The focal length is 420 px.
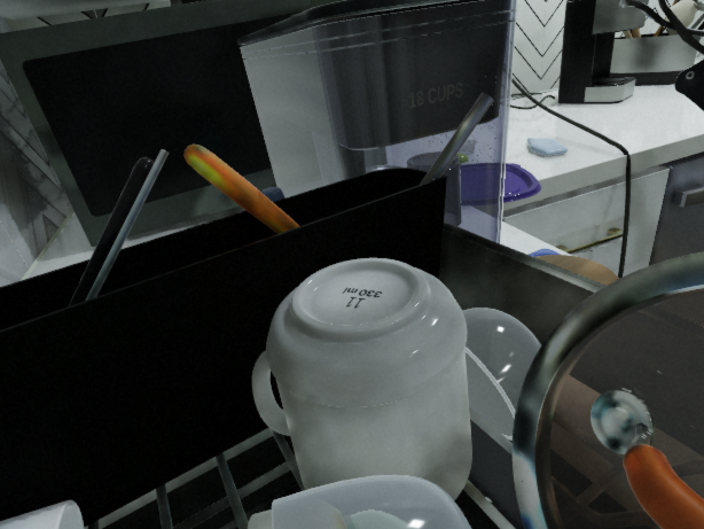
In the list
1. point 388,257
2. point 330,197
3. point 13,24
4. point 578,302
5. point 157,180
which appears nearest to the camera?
point 578,302

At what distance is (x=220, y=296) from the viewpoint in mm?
186

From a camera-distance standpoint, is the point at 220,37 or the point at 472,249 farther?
the point at 220,37

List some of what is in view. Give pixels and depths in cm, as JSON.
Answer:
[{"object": "steel straw", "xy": [480, 104], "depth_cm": 21.5}, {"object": "large rectangular container", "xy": [331, 8], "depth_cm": 22.4}]

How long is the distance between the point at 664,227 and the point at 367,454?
96.4cm

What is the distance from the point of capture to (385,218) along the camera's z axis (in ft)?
0.715

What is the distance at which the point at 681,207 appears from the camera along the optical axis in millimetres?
851

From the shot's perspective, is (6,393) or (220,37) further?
(220,37)

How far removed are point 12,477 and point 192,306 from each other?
96 mm

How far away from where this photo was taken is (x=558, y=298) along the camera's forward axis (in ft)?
0.689

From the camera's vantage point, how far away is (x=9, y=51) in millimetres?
546

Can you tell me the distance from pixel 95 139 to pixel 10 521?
1.935 feet

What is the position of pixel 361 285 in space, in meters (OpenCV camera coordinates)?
(0.004, 0.009, 0.177)

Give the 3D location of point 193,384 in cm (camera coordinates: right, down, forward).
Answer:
(-7.4, 5.6, 19.6)

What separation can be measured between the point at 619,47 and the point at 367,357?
59.47 inches

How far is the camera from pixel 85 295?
18.5 cm

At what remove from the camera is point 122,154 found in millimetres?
637

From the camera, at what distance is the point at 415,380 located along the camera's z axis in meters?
0.141
